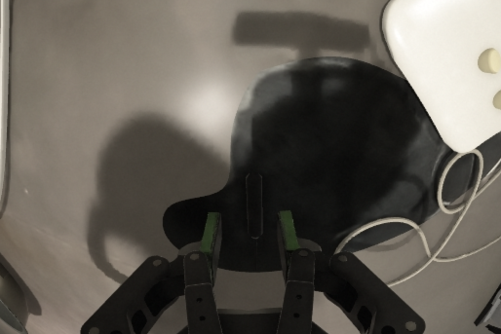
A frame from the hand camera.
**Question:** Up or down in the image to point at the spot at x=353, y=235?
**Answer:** down

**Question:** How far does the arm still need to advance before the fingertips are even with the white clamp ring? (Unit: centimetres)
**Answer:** ~1.7 centimeters

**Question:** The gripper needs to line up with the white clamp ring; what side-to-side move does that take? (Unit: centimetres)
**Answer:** left 23.2 centimeters

